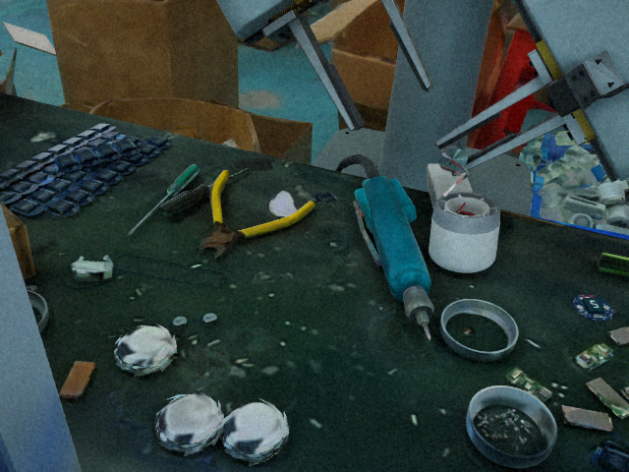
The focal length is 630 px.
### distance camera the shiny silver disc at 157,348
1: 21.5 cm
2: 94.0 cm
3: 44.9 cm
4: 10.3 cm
3

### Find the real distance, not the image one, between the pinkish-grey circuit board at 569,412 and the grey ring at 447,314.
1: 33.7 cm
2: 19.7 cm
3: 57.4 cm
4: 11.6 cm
4

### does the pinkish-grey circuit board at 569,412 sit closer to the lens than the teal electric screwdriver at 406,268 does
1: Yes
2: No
1

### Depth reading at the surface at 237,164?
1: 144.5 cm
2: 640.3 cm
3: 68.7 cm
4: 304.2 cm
3

